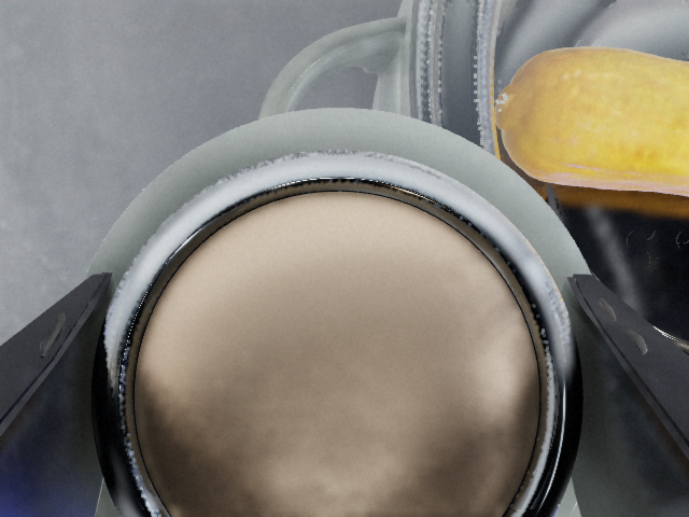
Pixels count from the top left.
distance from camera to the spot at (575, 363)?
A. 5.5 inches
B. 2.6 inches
B. 2.6 inches
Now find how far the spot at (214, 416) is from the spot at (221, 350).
0.2 inches.
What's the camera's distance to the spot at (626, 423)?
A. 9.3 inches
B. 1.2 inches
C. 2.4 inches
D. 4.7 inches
C. 2.4 inches
